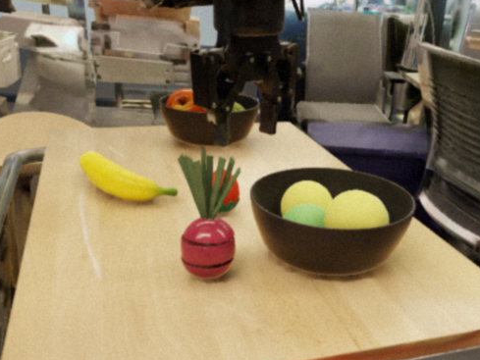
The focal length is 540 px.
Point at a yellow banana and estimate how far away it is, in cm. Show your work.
Pixel: (114, 185)
Endpoints: (118, 198), (130, 171)
Apparent size = √((130 - 118)² + (198 - 171)²) = 30 px
Actual size ≈ 3.6 cm
Distance = focal length × actual size / apparent size = 540 × 3.6 / 30 = 64.8 cm
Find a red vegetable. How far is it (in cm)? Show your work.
Pixel: (203, 190)
Endpoints: (208, 155), (215, 243)
Apparent size = √((215 - 208)² + (243 - 155)²) = 88 px
Actual size ≈ 8.0 cm
Distance = focal length × actual size / apparent size = 540 × 8.0 / 88 = 49.1 cm
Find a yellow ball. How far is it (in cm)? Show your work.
Pixel: (363, 216)
Endpoints: (327, 209), (383, 209)
Apparent size = 383 - 327 = 56 px
Actual size ≈ 5.3 cm
Distance = focal length × actual size / apparent size = 540 × 5.3 / 56 = 51.1 cm
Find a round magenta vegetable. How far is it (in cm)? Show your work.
Pixel: (211, 257)
Endpoints: (180, 249), (235, 252)
Apparent size = √((235 - 180)² + (252 - 249)²) = 55 px
Actual size ≈ 5.1 cm
Distance = focal length × actual size / apparent size = 540 × 5.1 / 55 = 50.1 cm
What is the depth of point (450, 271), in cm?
55.6
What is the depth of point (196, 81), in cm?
54.4
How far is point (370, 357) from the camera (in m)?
0.43
